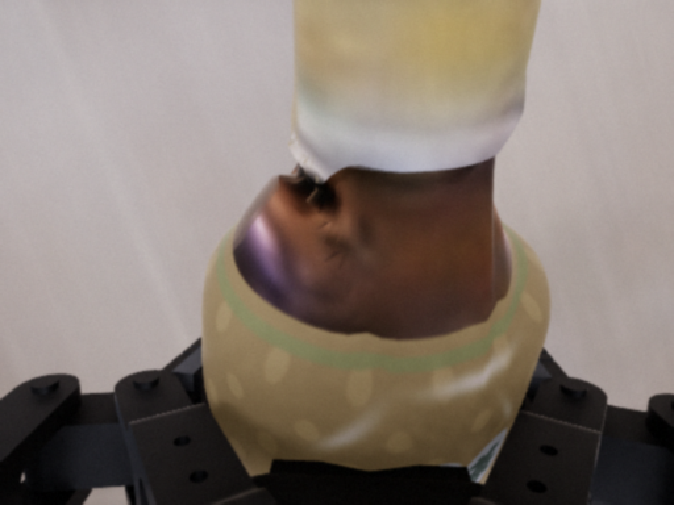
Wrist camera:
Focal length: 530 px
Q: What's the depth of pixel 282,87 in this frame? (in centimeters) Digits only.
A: 25.3
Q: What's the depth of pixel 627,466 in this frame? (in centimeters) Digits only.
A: 9.7
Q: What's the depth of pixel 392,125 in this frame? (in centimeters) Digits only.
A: 6.3
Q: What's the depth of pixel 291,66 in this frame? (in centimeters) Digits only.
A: 25.2
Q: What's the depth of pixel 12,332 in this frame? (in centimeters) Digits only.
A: 27.2
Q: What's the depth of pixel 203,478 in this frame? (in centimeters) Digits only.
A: 7.2
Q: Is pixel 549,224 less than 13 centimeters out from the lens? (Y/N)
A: N
